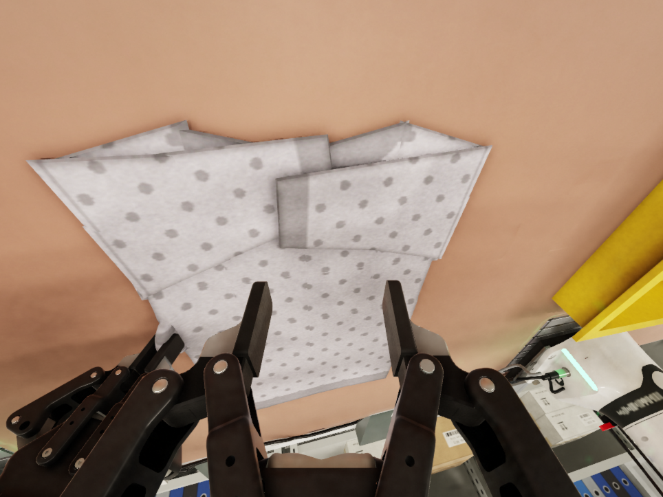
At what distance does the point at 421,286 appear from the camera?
0.329 meters

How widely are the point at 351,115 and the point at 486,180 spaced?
5.76 inches

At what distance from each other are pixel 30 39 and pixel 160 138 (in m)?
0.062

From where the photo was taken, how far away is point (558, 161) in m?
0.257

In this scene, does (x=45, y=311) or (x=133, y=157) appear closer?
(x=133, y=157)

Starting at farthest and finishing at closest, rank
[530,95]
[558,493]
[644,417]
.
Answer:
[644,417] > [530,95] > [558,493]

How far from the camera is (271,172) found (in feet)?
0.629

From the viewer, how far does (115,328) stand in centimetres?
26.5

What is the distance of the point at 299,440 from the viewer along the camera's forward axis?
1122mm

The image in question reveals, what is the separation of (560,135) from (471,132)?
92 millimetres

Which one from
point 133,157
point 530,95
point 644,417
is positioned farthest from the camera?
point 644,417

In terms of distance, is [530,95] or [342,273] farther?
[342,273]

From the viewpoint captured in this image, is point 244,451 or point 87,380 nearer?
point 244,451

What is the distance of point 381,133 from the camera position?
7.69 inches

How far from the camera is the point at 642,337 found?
2.385 ft

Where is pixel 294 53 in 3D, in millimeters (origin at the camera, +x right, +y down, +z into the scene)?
(-21, -111, 159)

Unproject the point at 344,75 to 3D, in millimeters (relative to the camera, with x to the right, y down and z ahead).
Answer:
(8, -106, 172)

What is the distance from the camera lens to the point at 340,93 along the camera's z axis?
0.178 meters

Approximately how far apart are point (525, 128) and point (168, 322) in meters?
0.350

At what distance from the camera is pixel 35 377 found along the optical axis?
283 millimetres

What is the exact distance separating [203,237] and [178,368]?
0.209 metres

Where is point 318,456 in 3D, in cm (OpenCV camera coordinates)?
(-6.7, 114.5, 151.5)

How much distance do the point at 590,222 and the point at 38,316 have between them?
0.575 meters
